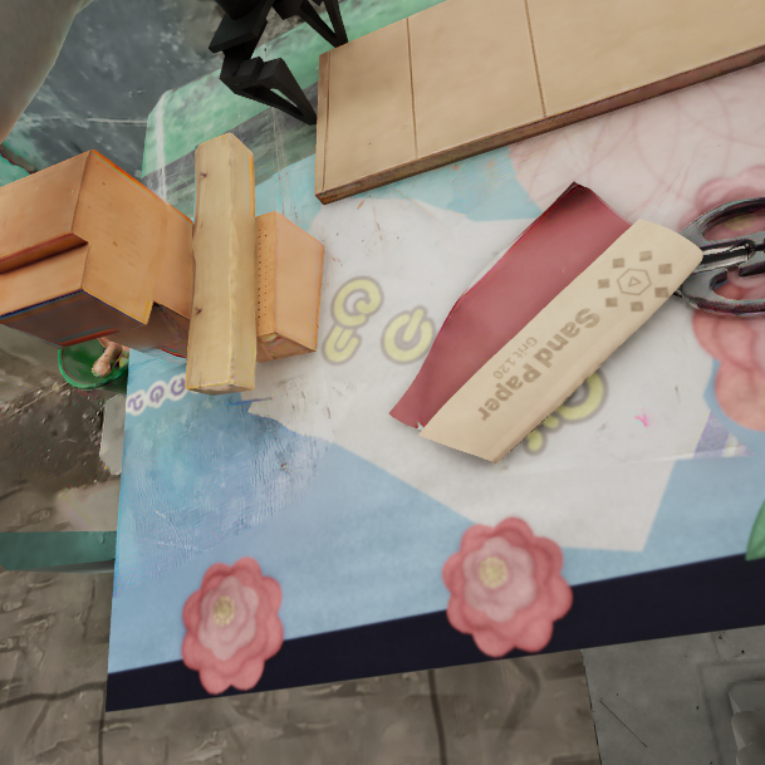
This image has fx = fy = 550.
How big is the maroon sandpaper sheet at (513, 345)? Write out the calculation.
Real size ≈ 20.7 cm
Endpoints: (422, 437), (640, 218)
Size in the image = √((640 − 422)² + (437 − 218)²) = 309 px
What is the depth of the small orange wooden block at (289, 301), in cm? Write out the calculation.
Real size ≈ 11.5 cm
Endpoints: (289, 219), (289, 356)
Size in the image = 356 − 219 = 137 px
Depth = focal length × real size / size in the image = 550 × 11.5 / 137 = 46.2 cm
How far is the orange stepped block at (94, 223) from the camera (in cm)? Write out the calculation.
Real size ≈ 13.4 cm
Endpoints: (79, 344), (103, 156)
Size in the image = √((103 − 79)² + (344 − 156)²) = 190 px
Depth = focal length × real size / size in the image = 550 × 13.4 / 190 = 38.8 cm
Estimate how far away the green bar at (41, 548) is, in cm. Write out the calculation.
Real size ≈ 9.6 cm
Endpoints: (41, 531), (41, 571)
Size in the image = 571 − 531 = 40 px
Depth = focal length × real size / size in the image = 550 × 9.6 / 40 = 132.0 cm
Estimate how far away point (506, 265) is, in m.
0.42
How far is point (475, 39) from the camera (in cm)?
49.6
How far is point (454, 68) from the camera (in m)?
0.49
